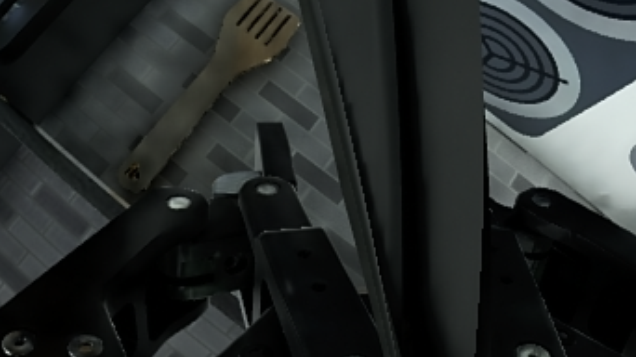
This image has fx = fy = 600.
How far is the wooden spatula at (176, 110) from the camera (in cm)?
41.1
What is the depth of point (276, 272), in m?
0.091
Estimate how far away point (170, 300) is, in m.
0.123
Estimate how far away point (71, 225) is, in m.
0.382
